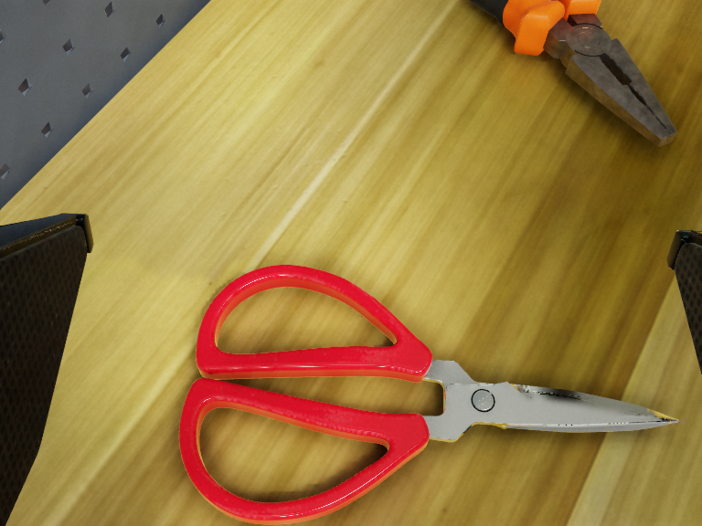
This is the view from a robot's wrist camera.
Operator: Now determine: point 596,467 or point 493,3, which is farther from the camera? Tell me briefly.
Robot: Looks like point 493,3.
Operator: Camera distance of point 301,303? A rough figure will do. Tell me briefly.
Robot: 27 centimetres.
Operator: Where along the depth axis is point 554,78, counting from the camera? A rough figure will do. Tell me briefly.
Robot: Estimated at 33 centimetres.
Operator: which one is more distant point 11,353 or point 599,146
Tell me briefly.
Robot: Point 599,146 is the farther one.
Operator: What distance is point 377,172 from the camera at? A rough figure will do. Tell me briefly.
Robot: Its depth is about 30 centimetres.
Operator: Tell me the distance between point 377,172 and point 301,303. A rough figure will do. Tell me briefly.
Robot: About 7 centimetres apart.
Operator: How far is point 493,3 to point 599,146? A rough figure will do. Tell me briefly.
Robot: Straight line: 8 centimetres.
